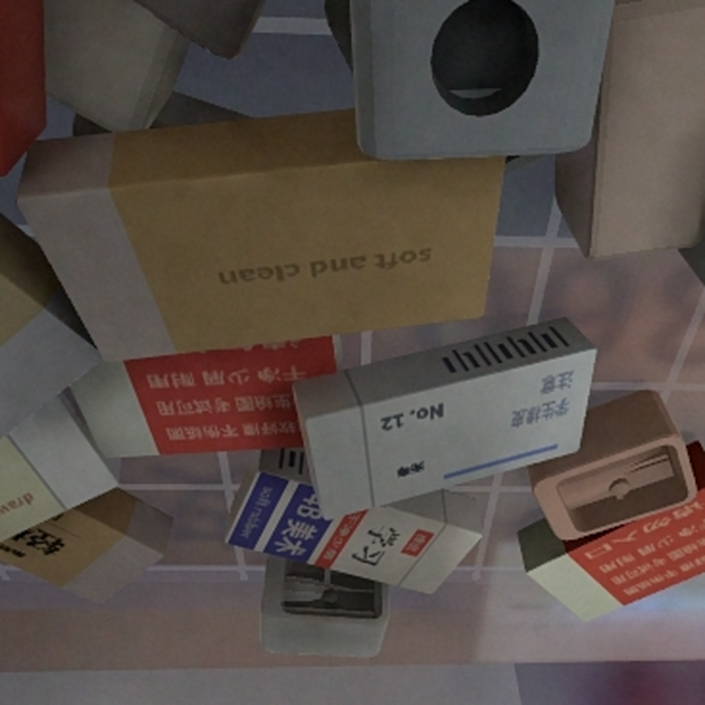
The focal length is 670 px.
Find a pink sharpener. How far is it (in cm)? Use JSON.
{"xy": [644, 454], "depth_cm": 12.7}
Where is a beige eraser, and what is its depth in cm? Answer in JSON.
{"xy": [187, 266], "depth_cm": 7.8}
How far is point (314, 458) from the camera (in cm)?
10.6
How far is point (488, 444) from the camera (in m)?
0.116
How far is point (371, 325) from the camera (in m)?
0.090
